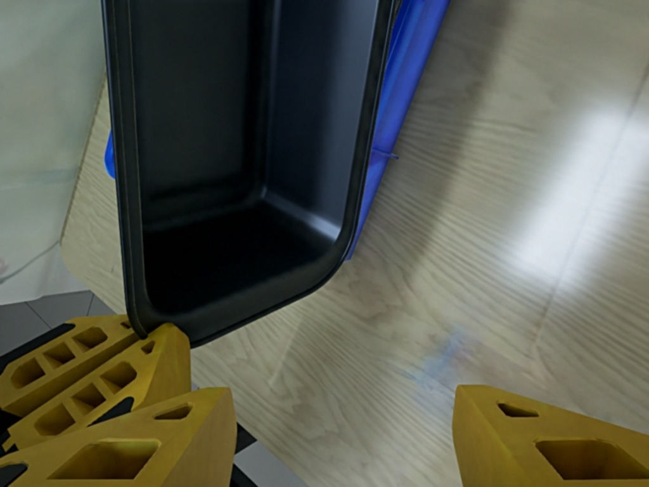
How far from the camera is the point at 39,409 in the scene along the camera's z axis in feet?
0.52

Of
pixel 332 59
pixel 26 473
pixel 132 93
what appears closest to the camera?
pixel 26 473

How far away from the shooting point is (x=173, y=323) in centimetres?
19.3

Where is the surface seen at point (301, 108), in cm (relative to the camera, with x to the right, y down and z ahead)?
(-1.2, -6.8, 24.2)

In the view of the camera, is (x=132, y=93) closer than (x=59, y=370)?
Yes

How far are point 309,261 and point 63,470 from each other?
7.38 inches

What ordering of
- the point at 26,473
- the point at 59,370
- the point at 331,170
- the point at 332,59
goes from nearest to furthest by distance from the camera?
the point at 26,473, the point at 59,370, the point at 332,59, the point at 331,170

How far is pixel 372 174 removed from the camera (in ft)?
1.26

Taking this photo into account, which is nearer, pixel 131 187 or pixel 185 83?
pixel 131 187

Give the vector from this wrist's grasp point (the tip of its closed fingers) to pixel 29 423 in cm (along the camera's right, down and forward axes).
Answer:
(-9.9, 2.7, 6.2)

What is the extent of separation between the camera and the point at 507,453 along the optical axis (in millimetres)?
65

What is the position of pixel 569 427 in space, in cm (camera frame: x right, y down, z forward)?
(3.6, 2.7, 7.1)

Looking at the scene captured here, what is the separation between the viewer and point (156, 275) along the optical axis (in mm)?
206

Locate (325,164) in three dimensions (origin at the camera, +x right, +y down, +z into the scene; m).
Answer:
(0.000, -0.041, 0.247)

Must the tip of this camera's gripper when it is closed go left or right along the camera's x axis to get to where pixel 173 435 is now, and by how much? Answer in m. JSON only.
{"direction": "left", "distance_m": 0.026}

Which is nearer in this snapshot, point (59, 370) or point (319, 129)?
point (59, 370)

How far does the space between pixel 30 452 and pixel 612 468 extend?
0.08 m

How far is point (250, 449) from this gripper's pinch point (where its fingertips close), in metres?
1.50

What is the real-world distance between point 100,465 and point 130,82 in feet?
0.36

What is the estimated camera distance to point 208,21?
207 millimetres

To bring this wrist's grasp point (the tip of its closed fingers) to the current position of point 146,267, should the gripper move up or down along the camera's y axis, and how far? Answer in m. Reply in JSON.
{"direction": "up", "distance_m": 0.021}

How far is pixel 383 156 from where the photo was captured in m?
0.39

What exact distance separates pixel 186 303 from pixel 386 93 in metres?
0.19

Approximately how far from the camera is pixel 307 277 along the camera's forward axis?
0.25 metres

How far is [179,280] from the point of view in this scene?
0.21 m

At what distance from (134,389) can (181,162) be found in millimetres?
107

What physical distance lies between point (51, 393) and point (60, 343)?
0.063 ft
